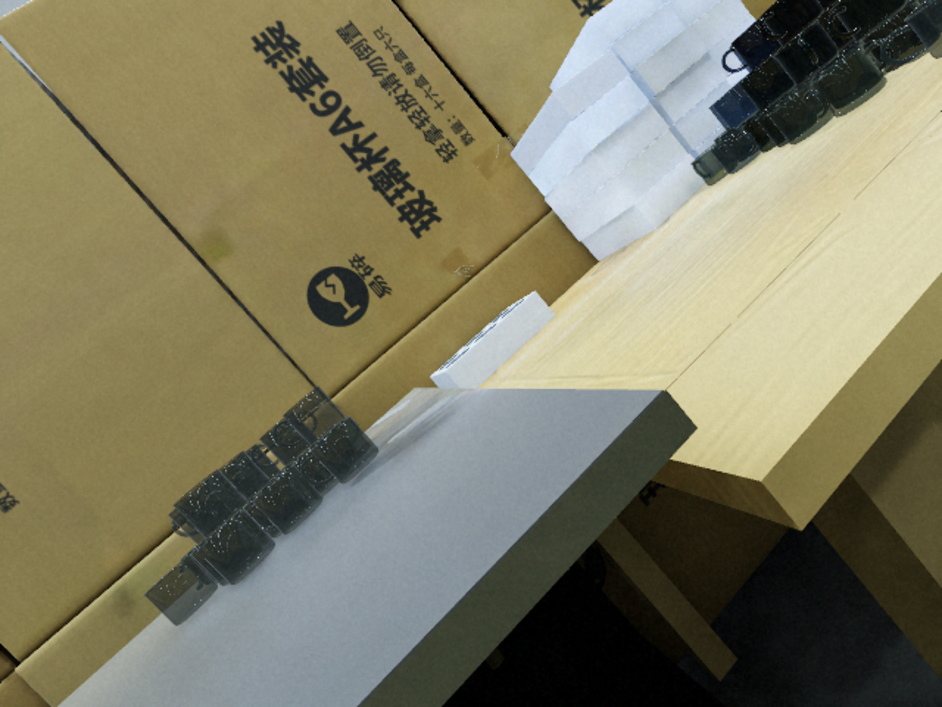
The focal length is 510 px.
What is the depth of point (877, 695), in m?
0.775
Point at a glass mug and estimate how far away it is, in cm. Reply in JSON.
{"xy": [855, 11], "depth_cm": 56.8}
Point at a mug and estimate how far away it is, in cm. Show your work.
Pixel: (243, 553)
Edges: (219, 529), (257, 567)
Size in the image = sqrt((257 - 219)^2 + (567 - 529)^2) = 54 px
Physical size ≈ 5.1 cm
Depth = focal length * physical size / size in the image = 510 * 5.1 / 54 = 48.2 cm
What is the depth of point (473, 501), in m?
0.210
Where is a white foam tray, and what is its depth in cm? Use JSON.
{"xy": [468, 377], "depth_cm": 83.0}
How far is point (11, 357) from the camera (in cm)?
85.4
